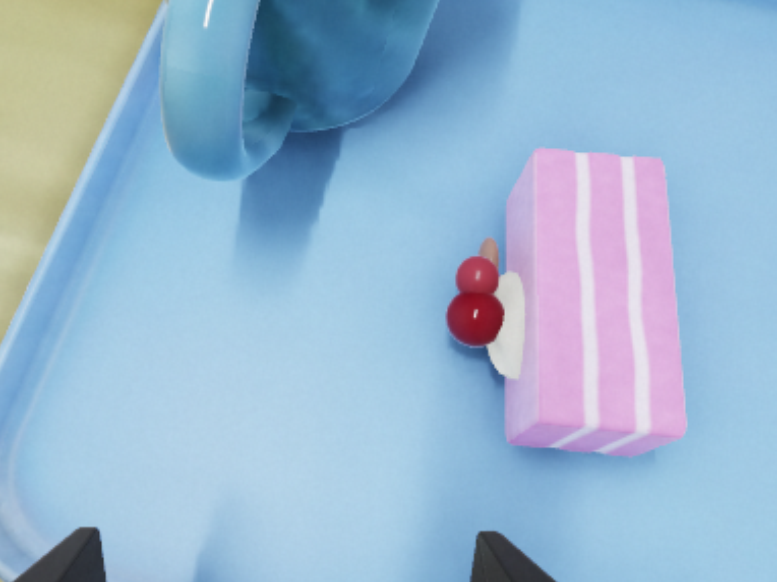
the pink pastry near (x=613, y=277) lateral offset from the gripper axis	7 centimeters right
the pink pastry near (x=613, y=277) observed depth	16 centimeters
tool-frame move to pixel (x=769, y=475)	11 centimeters right, 3 centimeters down, 6 centimeters forward
